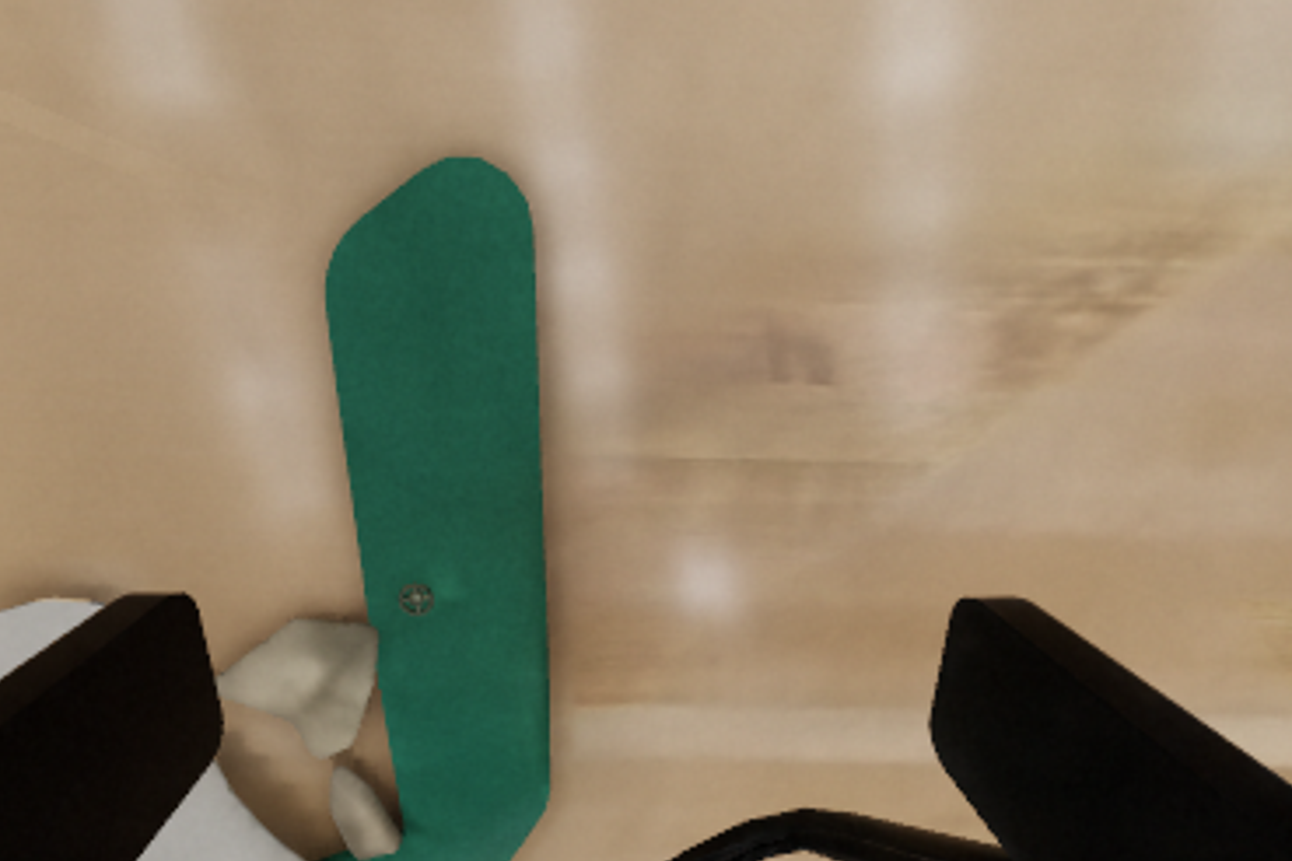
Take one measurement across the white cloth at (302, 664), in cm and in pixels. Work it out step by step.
Actual size ~ 4.5 cm
Opposite edges: (263, 640), (367, 705)
Apparent size = sqrt((367 - 263)**2 + (705 - 640)**2) = 123 px
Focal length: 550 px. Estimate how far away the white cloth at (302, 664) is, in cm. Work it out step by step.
Depth = focal length * actual size / apparent size = 550 * 4.5 / 123 = 20.1 cm
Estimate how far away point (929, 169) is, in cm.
16.9
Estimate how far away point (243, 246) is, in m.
0.171
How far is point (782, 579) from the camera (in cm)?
20.6
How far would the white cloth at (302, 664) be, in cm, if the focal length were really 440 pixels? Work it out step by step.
Depth = focal length * actual size / apparent size = 440 * 4.5 / 123 = 16.1 cm
